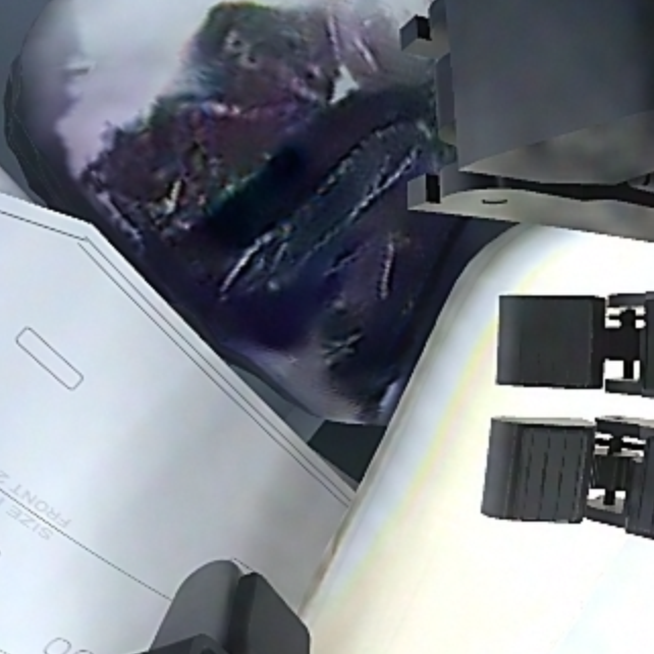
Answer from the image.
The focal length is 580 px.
Q: Give me the direct distance from point <282, 461> to point <347, 379>. (in centimetres)
A: approx. 8.1 cm
Q: How far is point <398, 5> from me, looking through this camera (centimetres)?
A: approx. 34.9 cm
Q: Compare the depth of point <102, 174> and point <347, 379>; which is closer to the camera?
A: point <102, 174>
Q: What's the straight distance from point <102, 174> over to point <312, 538> (centimetres)?
A: approx. 29.0 cm
Q: Tell me the distance between the camera and point <312, 538>. (in centimetres)
A: approx. 40.8 cm
Q: Tell me how far into the scene point <500, 510> sits, measured from the camera. (in centimetres)
A: approx. 12.4 cm
Q: Find the depth of point <502, 406>. (in centimetres)
A: approx. 26.6 cm
Q: What's the camera depth reading for point <282, 461> (centimetres)?
A: approx. 37.6 cm
